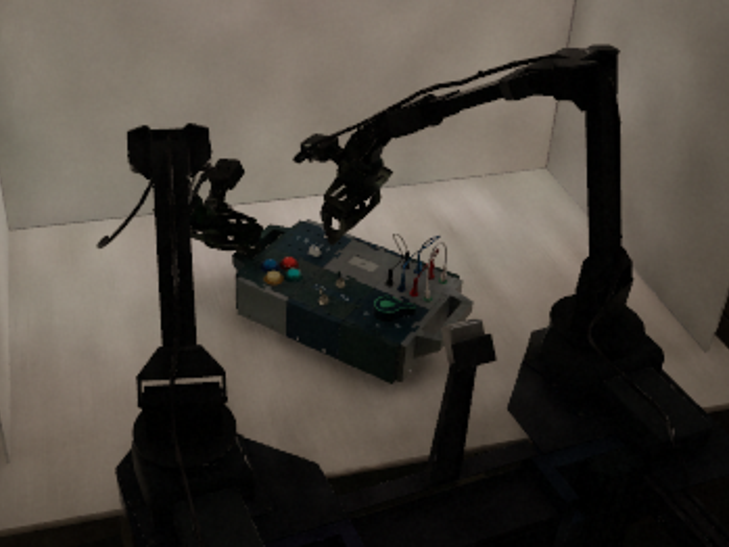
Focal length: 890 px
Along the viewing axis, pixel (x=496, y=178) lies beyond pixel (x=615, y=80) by 0.8 m.
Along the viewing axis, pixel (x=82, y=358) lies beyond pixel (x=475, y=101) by 0.2 m.
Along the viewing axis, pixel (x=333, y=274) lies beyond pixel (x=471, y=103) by 0.3 m.
